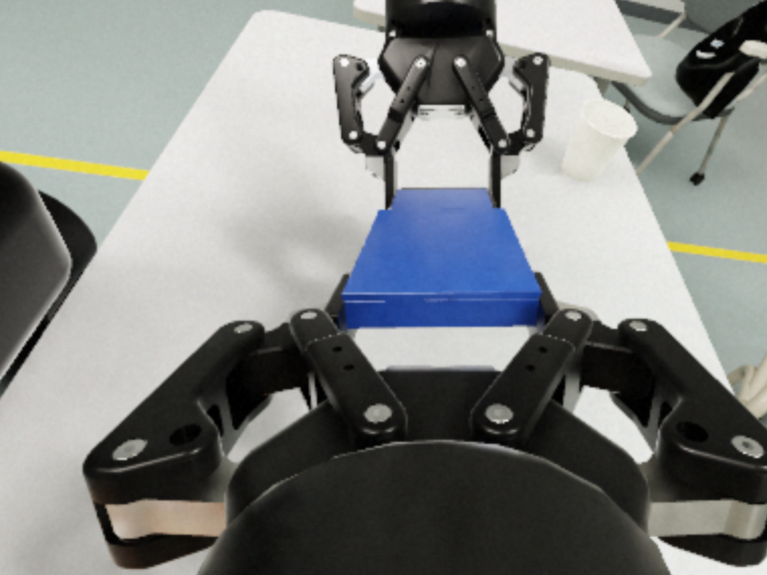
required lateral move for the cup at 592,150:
right
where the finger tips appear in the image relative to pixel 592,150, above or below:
below
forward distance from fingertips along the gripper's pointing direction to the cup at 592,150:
0.38 m
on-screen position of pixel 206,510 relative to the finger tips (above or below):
below
